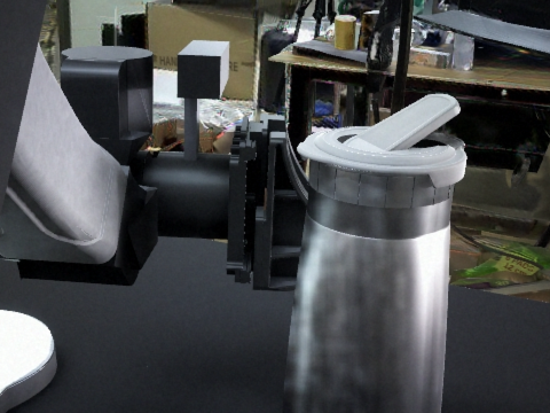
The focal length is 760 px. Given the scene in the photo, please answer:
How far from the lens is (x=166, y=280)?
787mm

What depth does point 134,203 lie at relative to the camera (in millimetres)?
437

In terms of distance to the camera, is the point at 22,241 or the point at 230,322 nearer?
the point at 22,241

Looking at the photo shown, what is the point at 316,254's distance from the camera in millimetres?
409

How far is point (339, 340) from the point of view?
1.336ft

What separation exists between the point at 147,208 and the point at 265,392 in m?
0.223

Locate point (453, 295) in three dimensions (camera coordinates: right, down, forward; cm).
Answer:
(18.2, 9.1, 78.5)

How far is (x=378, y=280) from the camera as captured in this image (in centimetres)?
39.4

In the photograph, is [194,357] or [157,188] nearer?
[157,188]

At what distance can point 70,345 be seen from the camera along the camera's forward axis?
2.142 ft

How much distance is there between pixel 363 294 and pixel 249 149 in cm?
11.9

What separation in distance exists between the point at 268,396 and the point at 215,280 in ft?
0.713

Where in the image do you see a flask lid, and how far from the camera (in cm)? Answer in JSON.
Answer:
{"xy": [401, 146], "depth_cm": 39.7}

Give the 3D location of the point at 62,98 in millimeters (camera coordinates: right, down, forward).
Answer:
(-91, -46, 322)

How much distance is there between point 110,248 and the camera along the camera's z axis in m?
0.386

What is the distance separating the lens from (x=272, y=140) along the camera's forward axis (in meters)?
0.456

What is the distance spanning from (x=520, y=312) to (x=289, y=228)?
14.29 inches
